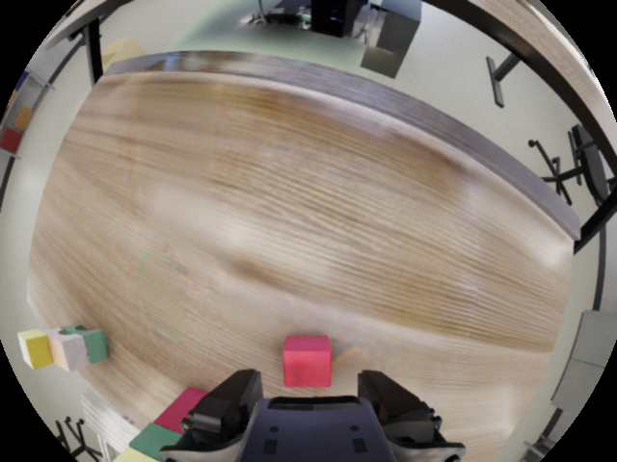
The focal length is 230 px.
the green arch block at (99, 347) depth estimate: 135 mm.
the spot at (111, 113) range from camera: 182 mm.
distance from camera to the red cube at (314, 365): 124 mm.
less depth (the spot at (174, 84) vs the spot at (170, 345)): The spot at (170, 345).
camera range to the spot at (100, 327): 150 mm.
